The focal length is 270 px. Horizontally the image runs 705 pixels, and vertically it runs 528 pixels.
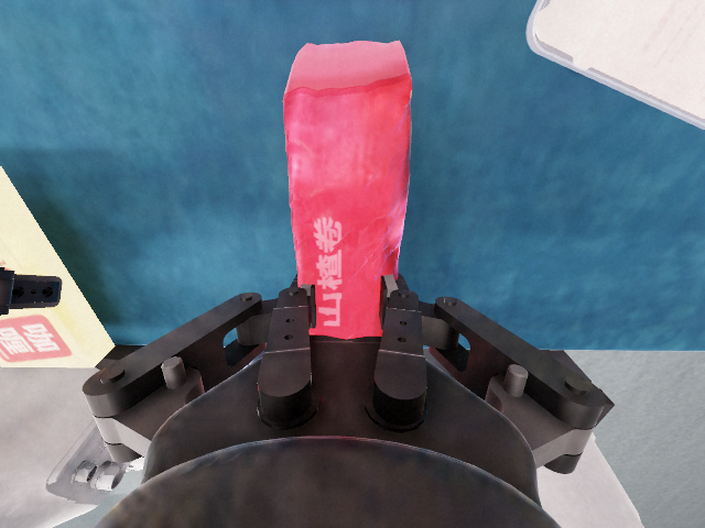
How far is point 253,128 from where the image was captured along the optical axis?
0.594ft

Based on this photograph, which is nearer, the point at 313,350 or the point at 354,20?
the point at 313,350

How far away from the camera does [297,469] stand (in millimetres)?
27

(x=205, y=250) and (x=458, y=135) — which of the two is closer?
(x=458, y=135)

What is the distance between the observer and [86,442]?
0.793 ft

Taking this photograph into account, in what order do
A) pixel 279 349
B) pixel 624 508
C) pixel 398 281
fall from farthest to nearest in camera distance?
pixel 624 508
pixel 398 281
pixel 279 349

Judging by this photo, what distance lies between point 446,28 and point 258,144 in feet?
0.440

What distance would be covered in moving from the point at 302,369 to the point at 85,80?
0.235 m

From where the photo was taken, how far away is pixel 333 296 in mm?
131

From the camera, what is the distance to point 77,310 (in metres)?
0.210

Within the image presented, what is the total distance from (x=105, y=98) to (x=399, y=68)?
193 mm

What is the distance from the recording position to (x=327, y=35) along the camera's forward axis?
0.158 metres

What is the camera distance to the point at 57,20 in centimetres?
15.6

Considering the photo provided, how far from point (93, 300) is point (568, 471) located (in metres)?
0.348

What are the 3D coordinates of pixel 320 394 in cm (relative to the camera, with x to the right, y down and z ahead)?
(-0.8, 3.2, 6.6)

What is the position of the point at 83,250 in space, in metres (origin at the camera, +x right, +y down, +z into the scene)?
(-0.225, -0.012, 0.225)

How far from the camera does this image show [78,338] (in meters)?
0.211
